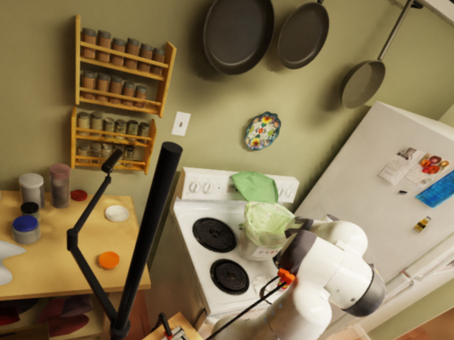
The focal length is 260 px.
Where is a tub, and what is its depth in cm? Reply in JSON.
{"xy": [29, 233], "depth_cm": 93.8}
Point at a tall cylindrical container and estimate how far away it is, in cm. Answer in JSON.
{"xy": [56, 176], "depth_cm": 103.5}
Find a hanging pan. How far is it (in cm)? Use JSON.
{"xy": [230, 45], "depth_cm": 97.7}
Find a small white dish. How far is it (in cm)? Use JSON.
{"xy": [115, 210], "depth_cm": 123.8}
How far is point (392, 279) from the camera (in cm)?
130.8
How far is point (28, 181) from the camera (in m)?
1.02
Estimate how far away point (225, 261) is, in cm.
122.1
